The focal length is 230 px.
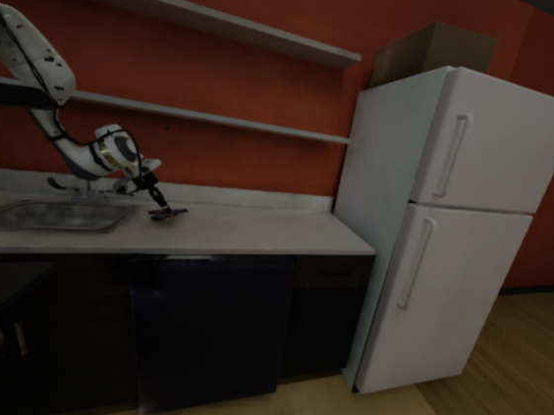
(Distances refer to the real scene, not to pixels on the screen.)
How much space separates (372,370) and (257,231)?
924 millimetres

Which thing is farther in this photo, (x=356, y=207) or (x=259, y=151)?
(x=259, y=151)

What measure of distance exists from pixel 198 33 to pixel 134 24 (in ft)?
0.931

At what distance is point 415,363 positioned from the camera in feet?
3.848

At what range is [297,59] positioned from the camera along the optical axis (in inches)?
52.30

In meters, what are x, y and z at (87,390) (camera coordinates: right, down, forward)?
(-0.764, 0.757, 1.030)

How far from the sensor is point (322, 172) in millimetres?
1556

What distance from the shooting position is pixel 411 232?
2.953 feet

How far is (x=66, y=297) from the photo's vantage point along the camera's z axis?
2.940 ft

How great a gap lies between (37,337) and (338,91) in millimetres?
1788

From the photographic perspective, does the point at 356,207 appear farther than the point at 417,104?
Yes

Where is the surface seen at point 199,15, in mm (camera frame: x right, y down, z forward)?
(-323, -839, 1064)

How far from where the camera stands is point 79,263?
0.867 meters

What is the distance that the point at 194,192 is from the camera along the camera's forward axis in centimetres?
145.3

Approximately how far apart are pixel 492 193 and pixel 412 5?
123.9 centimetres

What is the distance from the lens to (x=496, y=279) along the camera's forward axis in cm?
108.8

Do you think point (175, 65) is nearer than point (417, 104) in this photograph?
No

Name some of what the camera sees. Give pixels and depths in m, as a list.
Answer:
- drawer (355, 265): 1.075 m
- dark rectangular panel (247, 309): 0.984 m
